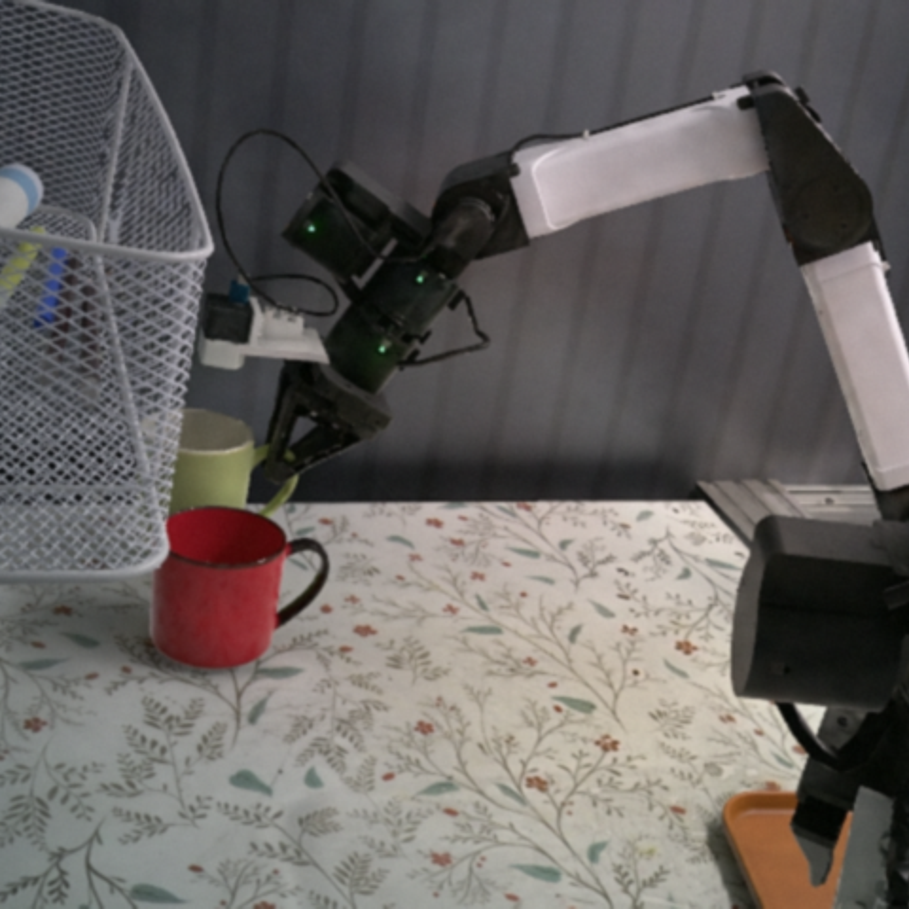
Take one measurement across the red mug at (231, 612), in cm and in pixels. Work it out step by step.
Real size ≈ 11.5 cm
Endpoints: (220, 668), (253, 511)
Size in pixels = sqrt((253 - 220)^2 + (668 - 511)^2) = 160 px
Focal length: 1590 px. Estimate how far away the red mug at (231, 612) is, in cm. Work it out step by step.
Distance = focal length * real size / size in pixels = 1590 * 11.5 / 160 = 114.3 cm
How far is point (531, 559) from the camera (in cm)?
133.8
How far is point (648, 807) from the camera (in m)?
1.044
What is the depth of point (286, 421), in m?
1.169
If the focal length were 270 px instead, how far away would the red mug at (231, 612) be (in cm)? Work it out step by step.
Distance = focal length * real size / size in pixels = 270 * 11.5 / 160 = 19.4 cm
